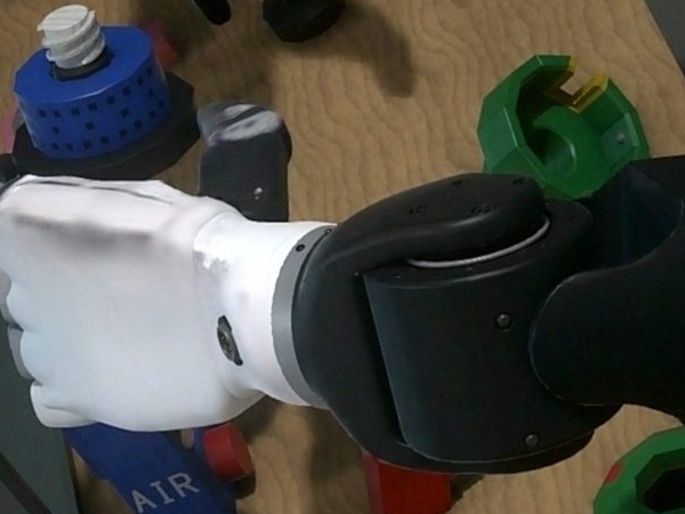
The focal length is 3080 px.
How far does the blue perforated ring @ [87, 114] sit from the point at [7, 280]? No need to be exact. Answer: About 7 centimeters.
Distance of the blue perforated ring @ [87, 114] from the lens? No need to be exact. Answer: About 101 centimeters.
Checking: how far is the point at [297, 254] from my camera right now? No need to be exact. Answer: About 89 centimeters.
